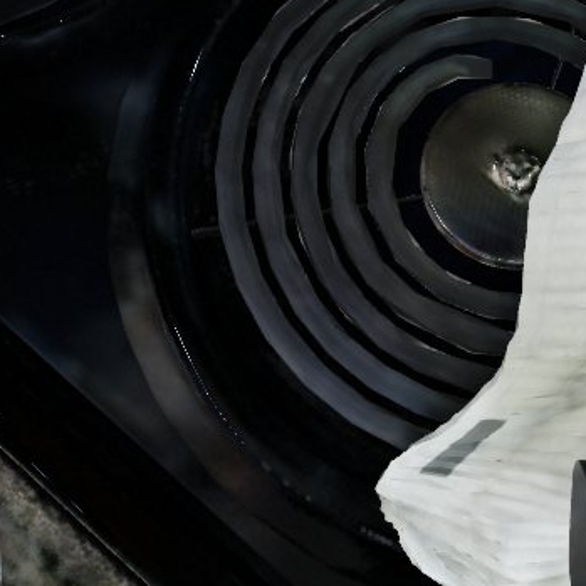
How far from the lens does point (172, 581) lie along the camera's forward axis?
15.72 inches

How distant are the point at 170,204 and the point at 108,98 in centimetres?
4.5

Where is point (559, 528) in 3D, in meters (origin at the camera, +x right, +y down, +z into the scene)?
(0.075, 0.066, 0.379)

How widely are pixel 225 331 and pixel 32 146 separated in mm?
88

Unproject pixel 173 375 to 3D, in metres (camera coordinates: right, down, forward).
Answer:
(-0.037, 0.025, 0.421)

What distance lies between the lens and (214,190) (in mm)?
446

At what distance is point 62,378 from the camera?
0.423 meters

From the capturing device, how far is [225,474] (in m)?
0.415

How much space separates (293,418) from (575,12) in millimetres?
160

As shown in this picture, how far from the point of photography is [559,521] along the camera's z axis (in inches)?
14.86

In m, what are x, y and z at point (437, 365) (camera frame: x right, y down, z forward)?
(0.044, 0.022, 0.407)

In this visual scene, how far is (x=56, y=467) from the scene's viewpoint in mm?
408

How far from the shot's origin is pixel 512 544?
0.383 meters

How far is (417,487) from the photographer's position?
1.293ft

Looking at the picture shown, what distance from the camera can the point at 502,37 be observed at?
432mm
